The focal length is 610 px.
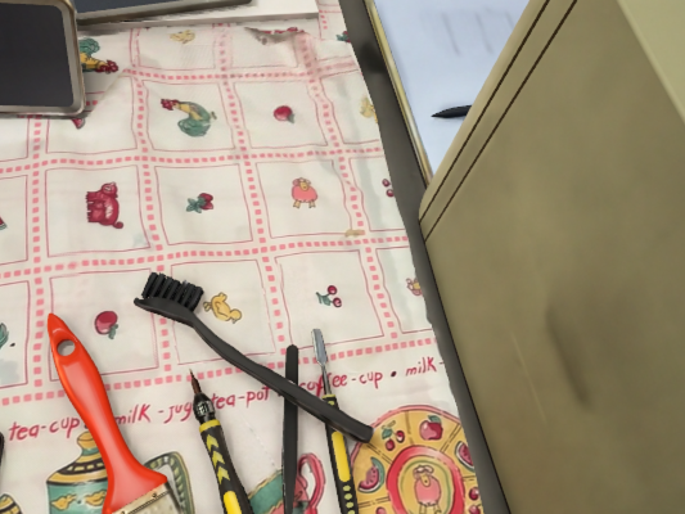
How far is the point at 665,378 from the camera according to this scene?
25.1 cm

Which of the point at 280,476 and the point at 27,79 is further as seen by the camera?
the point at 27,79

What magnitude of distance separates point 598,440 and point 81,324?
1.034 ft

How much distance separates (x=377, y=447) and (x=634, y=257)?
0.211m

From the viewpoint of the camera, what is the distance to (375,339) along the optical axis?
16.91 inches

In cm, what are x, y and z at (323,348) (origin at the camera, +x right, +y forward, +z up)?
(-1.3, 41.9, -6.3)

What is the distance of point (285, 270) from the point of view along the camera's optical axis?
44.4cm

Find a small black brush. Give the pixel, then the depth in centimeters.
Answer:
(184,298), 41.0 centimeters

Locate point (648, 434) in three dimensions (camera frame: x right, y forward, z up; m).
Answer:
(0.130, 0.265, -0.076)

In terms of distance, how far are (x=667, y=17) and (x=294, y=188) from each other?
28.5cm

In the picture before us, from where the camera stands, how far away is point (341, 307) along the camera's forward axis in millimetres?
433

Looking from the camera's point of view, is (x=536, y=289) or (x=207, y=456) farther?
(x=207, y=456)

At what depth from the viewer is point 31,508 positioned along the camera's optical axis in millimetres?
348

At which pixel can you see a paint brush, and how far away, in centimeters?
(88, 386), 37.1 centimeters

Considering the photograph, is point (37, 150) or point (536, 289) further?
point (37, 150)

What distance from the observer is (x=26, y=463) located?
0.357 meters

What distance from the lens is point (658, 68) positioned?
23.5 centimetres

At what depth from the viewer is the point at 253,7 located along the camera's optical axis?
0.550 metres

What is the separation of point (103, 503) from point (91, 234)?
0.583ft

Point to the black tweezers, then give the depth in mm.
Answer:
[287,458], 377 mm
